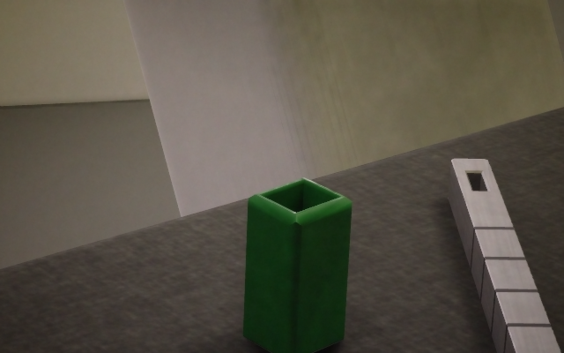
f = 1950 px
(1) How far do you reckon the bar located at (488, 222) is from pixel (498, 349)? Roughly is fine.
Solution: Looks like 2 in.
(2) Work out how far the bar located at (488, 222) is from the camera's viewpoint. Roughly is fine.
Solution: It's 23 in away.
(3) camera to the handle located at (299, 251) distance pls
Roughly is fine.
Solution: The camera is 20 in from the handle located at (299, 251).
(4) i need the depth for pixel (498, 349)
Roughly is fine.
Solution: It's 21 in away.
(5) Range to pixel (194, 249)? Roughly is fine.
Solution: It's about 23 in away.
